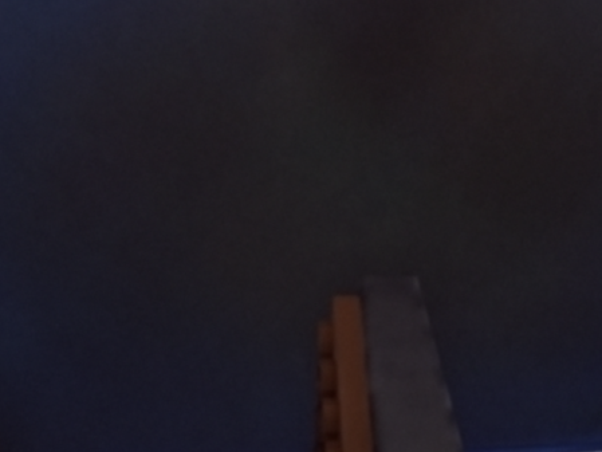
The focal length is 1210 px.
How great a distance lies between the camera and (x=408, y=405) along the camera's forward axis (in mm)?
82

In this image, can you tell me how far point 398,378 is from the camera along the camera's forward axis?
8.4cm

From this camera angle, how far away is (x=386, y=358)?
86mm

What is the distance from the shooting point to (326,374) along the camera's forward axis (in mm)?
88

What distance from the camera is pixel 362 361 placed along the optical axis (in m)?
0.09

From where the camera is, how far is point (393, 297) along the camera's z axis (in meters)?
0.09

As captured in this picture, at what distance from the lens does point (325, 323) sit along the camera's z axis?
0.09 m

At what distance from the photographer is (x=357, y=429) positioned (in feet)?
0.27
